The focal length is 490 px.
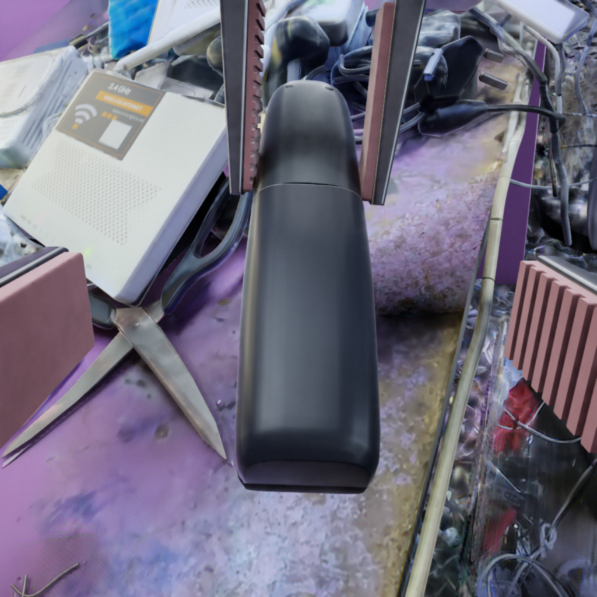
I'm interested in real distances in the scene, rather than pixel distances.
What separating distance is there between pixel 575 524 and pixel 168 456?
116.3cm

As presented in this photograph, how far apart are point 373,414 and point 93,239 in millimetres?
277

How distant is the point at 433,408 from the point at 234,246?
0.16 metres

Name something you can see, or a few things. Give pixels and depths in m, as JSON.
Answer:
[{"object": "scissors", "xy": [129, 323], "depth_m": 0.320}, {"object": "black elongated case", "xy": [303, 337], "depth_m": 0.111}, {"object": "cable", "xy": [543, 87], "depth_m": 0.363}, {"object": "white router", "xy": [91, 178], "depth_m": 0.351}]

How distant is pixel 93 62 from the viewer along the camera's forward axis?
1.620ft

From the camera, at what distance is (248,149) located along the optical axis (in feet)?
0.51

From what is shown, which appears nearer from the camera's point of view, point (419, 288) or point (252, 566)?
point (252, 566)

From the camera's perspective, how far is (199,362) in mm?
304

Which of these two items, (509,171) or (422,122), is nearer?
(509,171)

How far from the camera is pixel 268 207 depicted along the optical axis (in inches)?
5.64

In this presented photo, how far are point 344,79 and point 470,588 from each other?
1.13 metres

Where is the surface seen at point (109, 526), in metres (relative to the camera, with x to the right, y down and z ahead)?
(-0.098, 0.118, 0.256)

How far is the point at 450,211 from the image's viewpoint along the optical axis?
12.57 inches

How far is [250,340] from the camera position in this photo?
0.370ft

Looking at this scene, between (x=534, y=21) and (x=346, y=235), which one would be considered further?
(x=534, y=21)

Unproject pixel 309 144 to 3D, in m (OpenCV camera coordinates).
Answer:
(0.004, -0.052, 0.167)

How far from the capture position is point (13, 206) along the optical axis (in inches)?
15.09

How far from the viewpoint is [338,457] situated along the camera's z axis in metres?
0.10
